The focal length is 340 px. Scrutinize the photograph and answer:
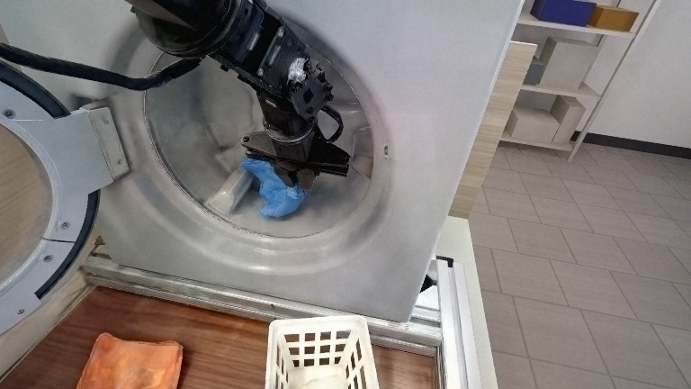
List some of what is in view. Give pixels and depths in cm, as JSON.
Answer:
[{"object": "white basket", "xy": [324, 375], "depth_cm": 37.2}]

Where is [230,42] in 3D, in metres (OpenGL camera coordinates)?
(-0.051, 0.068, -0.152)

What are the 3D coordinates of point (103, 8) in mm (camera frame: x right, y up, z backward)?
(-171, 132, -241)

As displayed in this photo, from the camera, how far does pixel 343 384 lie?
36.6 cm

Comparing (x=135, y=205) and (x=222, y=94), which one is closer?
(x=135, y=205)

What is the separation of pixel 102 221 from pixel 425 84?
37.1 centimetres

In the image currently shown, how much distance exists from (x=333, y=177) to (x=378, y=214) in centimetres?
13.9

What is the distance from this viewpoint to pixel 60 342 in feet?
1.236

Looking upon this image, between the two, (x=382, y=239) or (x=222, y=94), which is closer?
(x=382, y=239)

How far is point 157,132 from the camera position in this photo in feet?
1.144

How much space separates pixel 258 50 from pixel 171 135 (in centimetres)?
24.7

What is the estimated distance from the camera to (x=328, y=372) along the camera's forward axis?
37.5 centimetres

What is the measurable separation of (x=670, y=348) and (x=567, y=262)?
0.509 m

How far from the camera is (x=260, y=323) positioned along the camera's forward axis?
41.7 centimetres

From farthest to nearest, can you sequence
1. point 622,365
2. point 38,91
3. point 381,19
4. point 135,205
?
point 622,365 → point 135,205 → point 38,91 → point 381,19

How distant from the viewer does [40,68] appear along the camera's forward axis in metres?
0.107

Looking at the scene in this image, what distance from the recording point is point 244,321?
16.41 inches

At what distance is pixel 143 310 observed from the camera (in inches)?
16.42
